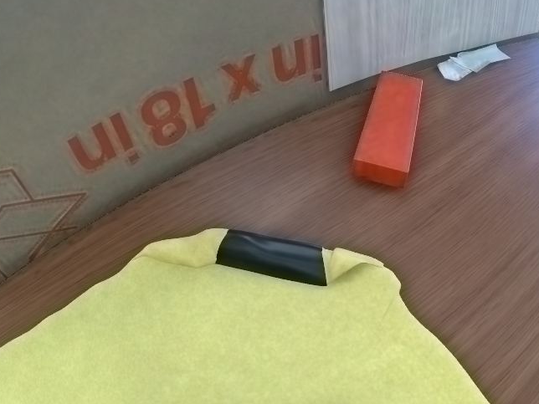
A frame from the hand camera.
How much is the width of the red block, in centimeters? No need to be exact.
Somewhere near 3 cm.
Give the depth of the red block relative to the camera. (Unit: centimeters) No need to be exact.
Roughly 17 cm from the viewpoint.
